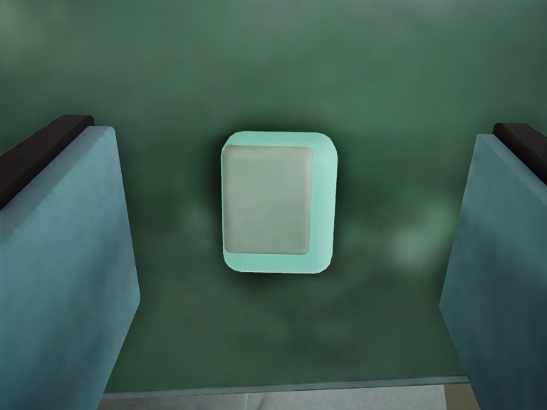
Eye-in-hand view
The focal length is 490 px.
### distance from the pale green block at pixel (259,190) to the point at (324,387)?
Options: 5.3 cm | 24.3 cm | 11.4 cm
5.3 cm

### farther from camera: the point at (258,246) than the point at (30,303)?
Options: No | Yes
Yes

### What distance is the pale green block at pixel (259,190) from the camera at?
Options: 3.7 cm | 8.2 cm | 1.7 cm
8.2 cm

### Depth of the point at (153,408) from the viewer?
Options: 96.6 cm | 34.1 cm | 162.6 cm | 57.4 cm
34.1 cm

### Estimate the distance from the camera to the point at (167,403).
Options: 35.0 cm | 73.7 cm
35.0 cm

### depth from camera for the point at (277,192)
Options: 3.9 cm | 5.7 cm | 8.2 cm | 2.7 cm
8.2 cm

### Can you estimate how far the point at (476,312) is from the point at (277,192)?
Options: 17.8 cm | 10.4 cm | 3.6 cm | 6.1 cm
3.6 cm

